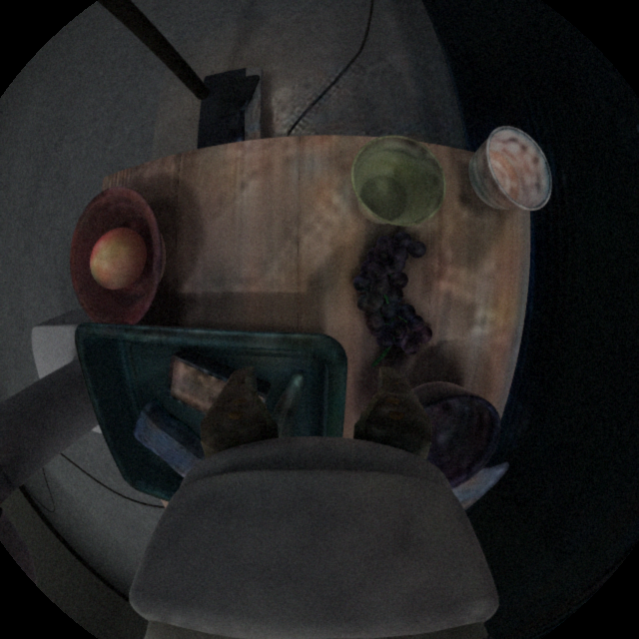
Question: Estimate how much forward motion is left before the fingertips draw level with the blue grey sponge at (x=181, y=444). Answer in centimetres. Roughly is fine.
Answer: 8cm.

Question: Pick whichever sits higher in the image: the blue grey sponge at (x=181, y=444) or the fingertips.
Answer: The fingertips.

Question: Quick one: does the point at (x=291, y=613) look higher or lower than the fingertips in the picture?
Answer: Lower.

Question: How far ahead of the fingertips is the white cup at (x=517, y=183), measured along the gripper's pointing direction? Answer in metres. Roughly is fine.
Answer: 0.10m.

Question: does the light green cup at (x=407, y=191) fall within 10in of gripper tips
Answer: Yes.

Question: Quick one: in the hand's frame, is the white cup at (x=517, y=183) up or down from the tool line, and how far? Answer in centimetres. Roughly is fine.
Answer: Up 20cm.

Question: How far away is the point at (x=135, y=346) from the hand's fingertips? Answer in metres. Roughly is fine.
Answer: 0.29m.

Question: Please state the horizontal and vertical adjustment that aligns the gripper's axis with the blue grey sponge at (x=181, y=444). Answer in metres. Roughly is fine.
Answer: Left 0.19m; down 0.15m.

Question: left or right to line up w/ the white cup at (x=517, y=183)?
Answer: Right.

